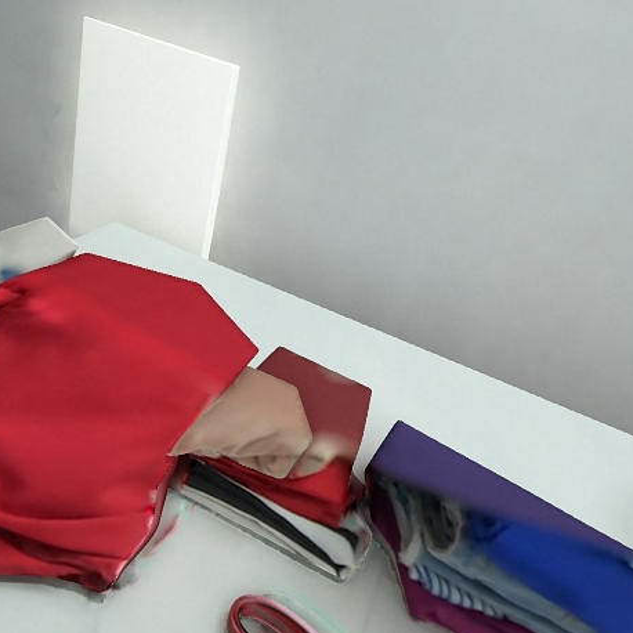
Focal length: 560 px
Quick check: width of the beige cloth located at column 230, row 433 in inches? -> 3.1
